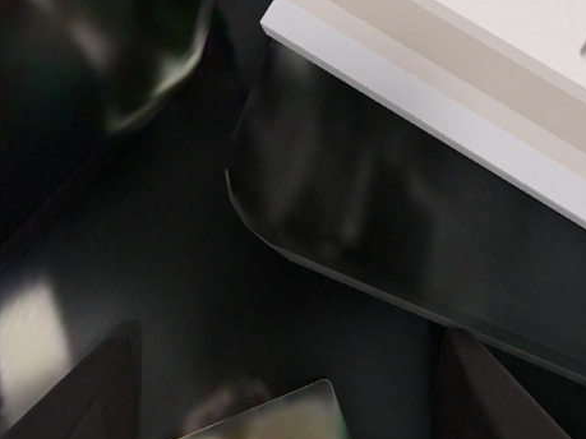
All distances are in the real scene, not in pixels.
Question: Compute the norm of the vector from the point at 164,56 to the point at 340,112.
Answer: That's roughly 2.7 cm.

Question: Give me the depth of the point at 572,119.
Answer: It's 9.8 cm away.

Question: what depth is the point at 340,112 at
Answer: I'd estimate 10.7 cm.

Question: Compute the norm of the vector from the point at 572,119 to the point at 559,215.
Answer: Just about 1.2 cm.

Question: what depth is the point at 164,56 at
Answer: The point at 164,56 sits about 11.7 cm away.

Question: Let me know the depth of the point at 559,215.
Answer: About 10.3 cm from the camera.

